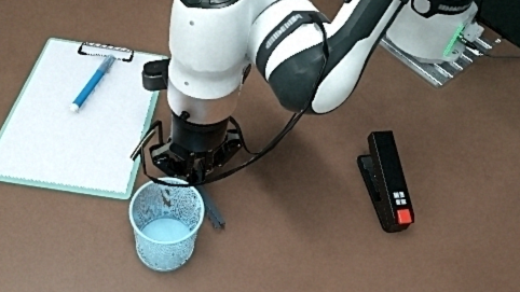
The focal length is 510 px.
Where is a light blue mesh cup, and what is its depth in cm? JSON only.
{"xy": [160, 234], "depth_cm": 73.2}
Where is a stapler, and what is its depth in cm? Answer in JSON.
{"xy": [390, 209], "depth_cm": 76.3}
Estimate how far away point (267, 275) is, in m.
0.72
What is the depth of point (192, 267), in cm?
70.9
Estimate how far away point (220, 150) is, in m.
0.77
